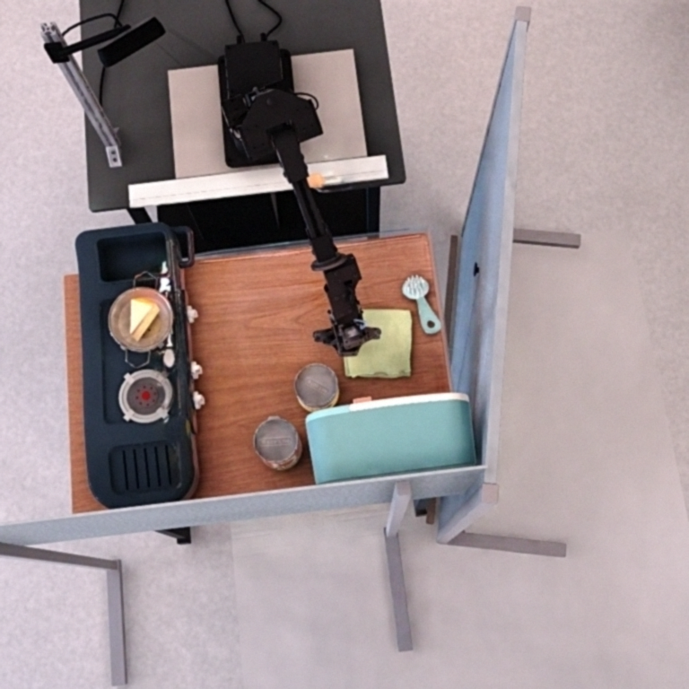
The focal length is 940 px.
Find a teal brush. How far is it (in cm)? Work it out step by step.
Pixel: (412, 286)
Edges: (410, 279), (438, 329)
Size in the image = sqrt((438 - 410)^2 + (329 - 279)^2) = 57 px
Actual size: about 9.5 cm
Distance = focal length * actual size / size in the image = 940 * 9.5 / 57 = 156.7 cm
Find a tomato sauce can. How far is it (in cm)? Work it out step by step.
Pixel: (283, 455)
Edges: (262, 460), (294, 427)
Size in the image = sqrt((294 - 262)^2 + (460 - 427)^2) = 46 px
Actual size: about 6.6 cm
Distance = focal length * actual size / size in the image = 940 * 6.6 / 46 = 134.9 cm
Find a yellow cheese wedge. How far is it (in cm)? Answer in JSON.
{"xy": [146, 309], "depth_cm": 140.9}
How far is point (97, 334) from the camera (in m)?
1.452
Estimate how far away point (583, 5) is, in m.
2.408
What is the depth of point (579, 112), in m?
2.329
